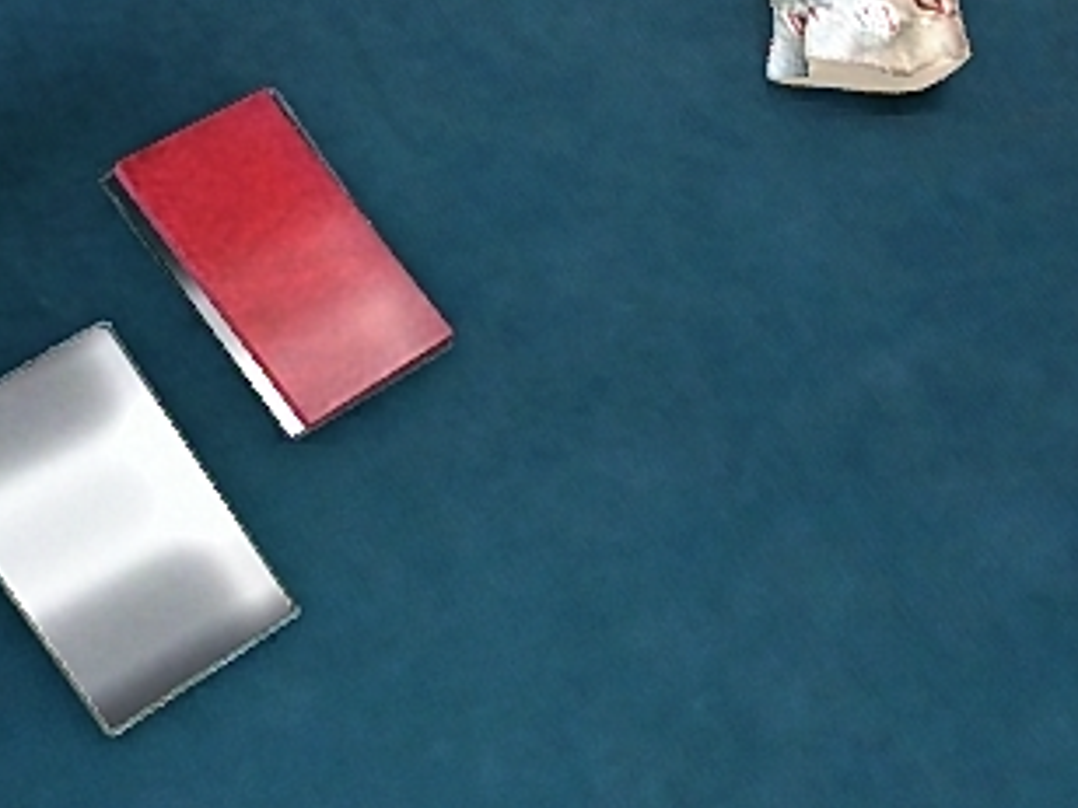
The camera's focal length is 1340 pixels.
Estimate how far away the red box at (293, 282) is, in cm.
50.1
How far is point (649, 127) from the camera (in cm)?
55.3
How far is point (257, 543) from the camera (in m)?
0.462
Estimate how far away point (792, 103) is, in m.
0.574
